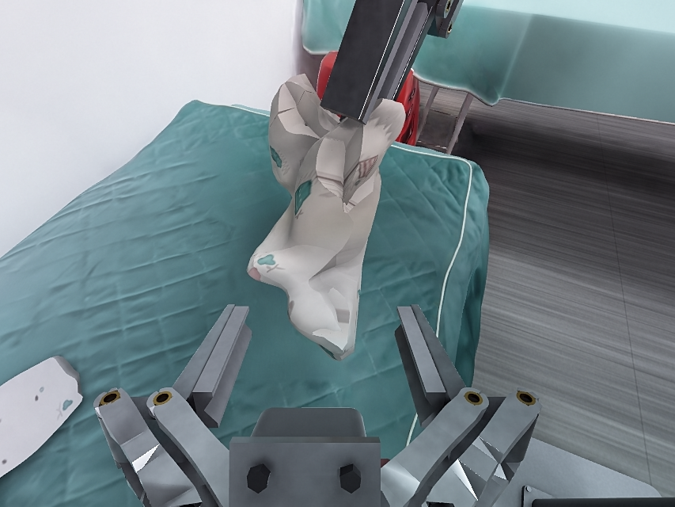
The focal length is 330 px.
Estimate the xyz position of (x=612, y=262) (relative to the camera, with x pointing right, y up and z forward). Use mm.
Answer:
(1035, -35, 1248)

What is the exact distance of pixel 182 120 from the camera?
2.029 ft

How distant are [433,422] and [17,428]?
382mm

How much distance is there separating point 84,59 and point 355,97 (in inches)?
21.79

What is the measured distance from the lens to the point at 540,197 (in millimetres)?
1454

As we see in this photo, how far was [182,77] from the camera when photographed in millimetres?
653

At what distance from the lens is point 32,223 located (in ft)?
1.57

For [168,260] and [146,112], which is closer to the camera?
[168,260]

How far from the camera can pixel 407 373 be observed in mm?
157

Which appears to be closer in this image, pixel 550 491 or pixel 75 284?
pixel 75 284

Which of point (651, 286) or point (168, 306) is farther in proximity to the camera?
point (651, 286)

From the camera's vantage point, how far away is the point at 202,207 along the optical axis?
1.583ft

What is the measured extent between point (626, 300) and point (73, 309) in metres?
1.52

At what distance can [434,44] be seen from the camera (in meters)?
0.89

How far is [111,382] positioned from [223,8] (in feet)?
2.48

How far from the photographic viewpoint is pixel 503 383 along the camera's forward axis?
970mm

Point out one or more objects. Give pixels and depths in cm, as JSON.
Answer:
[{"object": "printed baby garment", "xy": [310, 280], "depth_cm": 17.4}]

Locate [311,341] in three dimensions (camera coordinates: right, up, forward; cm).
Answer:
(-2.9, -9.8, 36.3)
